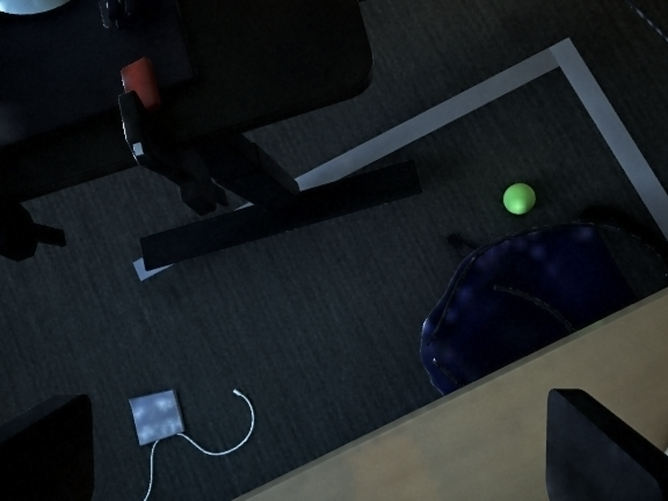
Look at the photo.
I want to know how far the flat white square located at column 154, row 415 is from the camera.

It's 46.7 inches away.

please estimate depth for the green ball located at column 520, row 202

41.4 inches.

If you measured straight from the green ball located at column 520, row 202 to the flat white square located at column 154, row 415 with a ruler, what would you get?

Approximately 36.4 inches.

